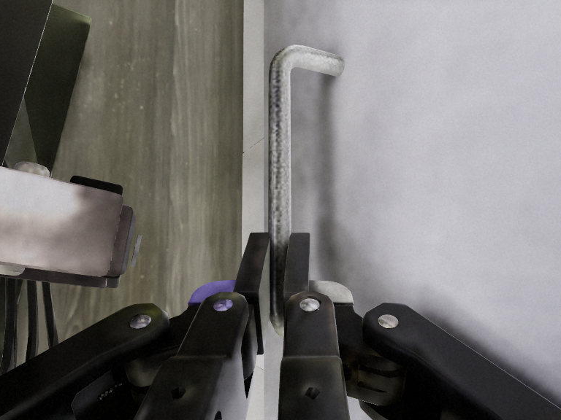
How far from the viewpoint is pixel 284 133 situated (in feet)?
0.46

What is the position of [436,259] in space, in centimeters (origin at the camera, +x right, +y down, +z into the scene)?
(4.3, 1.4, 10.6)

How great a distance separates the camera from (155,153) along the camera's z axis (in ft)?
2.80

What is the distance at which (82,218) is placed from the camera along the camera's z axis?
6.3cm

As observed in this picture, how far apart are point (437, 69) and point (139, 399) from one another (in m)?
0.12

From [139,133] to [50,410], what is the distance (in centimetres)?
82.7

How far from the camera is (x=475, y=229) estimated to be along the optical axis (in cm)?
9.5

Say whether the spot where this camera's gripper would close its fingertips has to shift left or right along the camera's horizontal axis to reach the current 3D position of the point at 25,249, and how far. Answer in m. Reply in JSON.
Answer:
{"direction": "left", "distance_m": 0.036}

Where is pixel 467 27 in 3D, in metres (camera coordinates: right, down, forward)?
(0.049, -0.047, 0.101)

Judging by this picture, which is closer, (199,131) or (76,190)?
(76,190)

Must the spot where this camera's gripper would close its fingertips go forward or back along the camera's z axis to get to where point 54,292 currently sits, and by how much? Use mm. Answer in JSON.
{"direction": "forward", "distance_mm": 608}

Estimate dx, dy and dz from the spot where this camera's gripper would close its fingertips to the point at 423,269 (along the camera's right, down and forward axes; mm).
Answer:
(40, 1, -33)

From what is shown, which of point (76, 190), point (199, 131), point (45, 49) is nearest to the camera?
point (76, 190)

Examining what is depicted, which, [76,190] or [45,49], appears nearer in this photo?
[76,190]

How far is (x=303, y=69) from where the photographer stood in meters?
0.19

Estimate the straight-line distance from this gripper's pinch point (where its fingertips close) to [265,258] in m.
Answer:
0.02

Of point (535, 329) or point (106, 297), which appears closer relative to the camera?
point (535, 329)

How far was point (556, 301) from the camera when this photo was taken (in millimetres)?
77

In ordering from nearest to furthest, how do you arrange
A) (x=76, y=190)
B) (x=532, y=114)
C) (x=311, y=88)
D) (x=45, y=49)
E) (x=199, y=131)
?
(x=76, y=190), (x=532, y=114), (x=311, y=88), (x=45, y=49), (x=199, y=131)

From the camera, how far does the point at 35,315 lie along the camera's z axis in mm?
241

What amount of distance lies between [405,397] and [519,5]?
9.6 cm

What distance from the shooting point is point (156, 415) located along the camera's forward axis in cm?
6.6

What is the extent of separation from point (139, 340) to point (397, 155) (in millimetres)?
87

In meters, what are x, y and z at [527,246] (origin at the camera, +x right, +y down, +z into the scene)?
(0.053, 0.008, 0.083)

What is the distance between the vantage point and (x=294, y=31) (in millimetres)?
198
